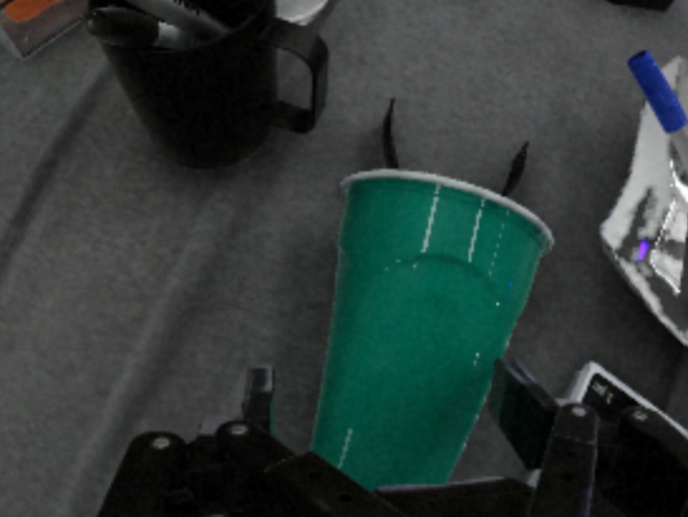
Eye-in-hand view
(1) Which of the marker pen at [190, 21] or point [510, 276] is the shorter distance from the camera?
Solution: Point [510, 276].
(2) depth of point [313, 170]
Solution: 280 millimeters.
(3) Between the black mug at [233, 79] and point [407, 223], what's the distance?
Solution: 96 millimeters.
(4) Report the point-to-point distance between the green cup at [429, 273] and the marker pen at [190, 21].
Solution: 160 millimeters.
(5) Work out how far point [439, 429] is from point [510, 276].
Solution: 62 millimeters.
